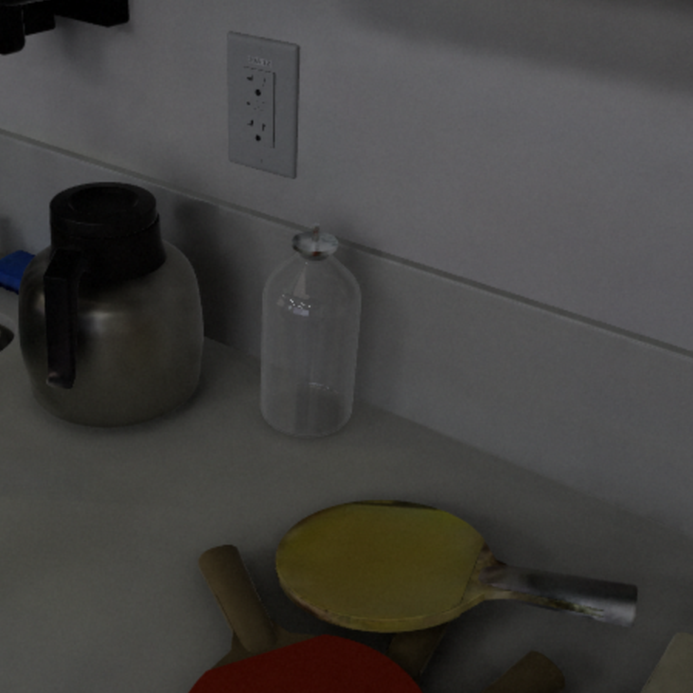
Question: How much further from the lens than the yellow table tennis bat at [337, 553] is the surface at [206, 281]? I need it in centimetres.
Answer: 24.3

Question: How far apart are the yellow table tennis bat at [337, 553] and the steel coffee carafe at [127, 304] in real space, point to point? I need it in centimetres.
Answer: 26.6

Question: The surface at [391, 59] is how far from the camera? I need it in centimetres.
Answer: 71.2

Question: Please tell me the depth of the steel coffee carafe at [127, 304] as seen from the camera. I need it in centimetres.
Answer: 74.9

